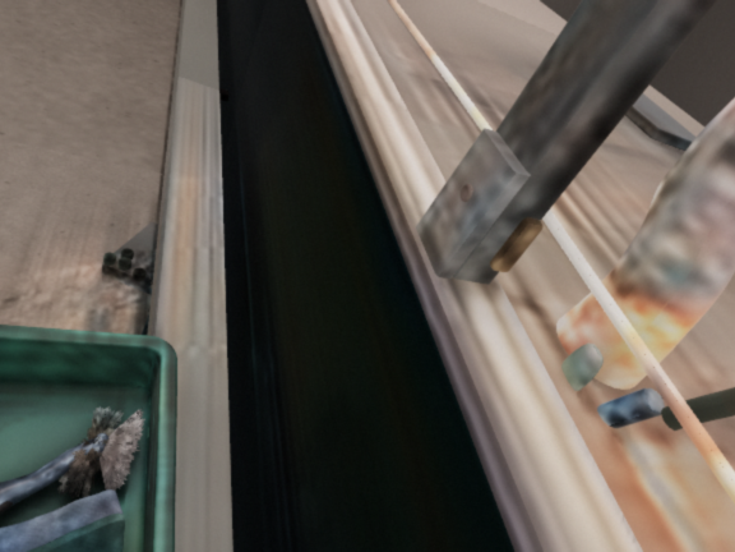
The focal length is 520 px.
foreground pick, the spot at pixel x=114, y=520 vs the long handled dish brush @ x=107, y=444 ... The spot at pixel x=114, y=520.
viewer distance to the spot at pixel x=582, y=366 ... 31.8 cm.
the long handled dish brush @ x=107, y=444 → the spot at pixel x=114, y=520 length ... 8.7 cm.
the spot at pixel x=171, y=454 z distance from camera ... 44.9 cm.
